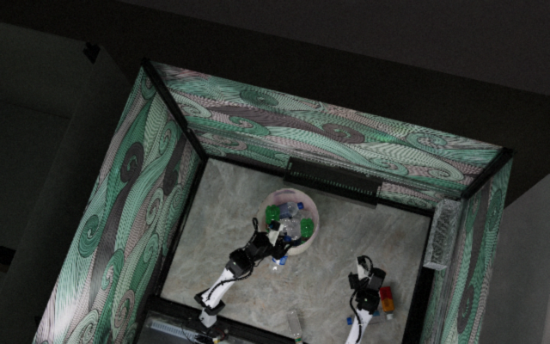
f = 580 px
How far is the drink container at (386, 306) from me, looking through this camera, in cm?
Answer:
251
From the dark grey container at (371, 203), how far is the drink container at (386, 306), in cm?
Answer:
49
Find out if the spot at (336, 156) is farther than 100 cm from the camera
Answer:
yes
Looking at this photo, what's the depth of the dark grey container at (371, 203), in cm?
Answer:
235
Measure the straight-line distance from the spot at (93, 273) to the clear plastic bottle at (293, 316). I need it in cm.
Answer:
93
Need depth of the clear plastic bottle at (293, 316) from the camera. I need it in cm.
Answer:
254
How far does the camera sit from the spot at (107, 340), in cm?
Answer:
232
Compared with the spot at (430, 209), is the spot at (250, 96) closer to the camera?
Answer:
yes
